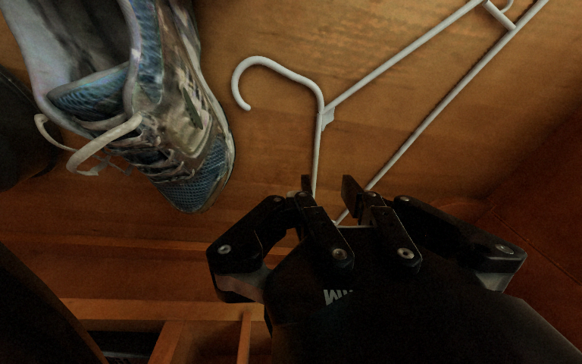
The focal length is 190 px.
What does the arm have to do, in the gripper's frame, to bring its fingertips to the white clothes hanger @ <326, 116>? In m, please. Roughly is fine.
Right 0.01 m, up 0.05 m, forward 0.08 m.
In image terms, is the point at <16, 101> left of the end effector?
Yep.
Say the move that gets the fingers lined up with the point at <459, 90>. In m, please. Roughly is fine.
Right 0.16 m, up 0.08 m.
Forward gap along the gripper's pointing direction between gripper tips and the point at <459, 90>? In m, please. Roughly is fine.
0.08 m.
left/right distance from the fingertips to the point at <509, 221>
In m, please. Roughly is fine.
Right 0.31 m.
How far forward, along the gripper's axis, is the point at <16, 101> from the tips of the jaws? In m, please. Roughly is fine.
0.06 m.
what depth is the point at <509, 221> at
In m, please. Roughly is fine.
0.30 m.
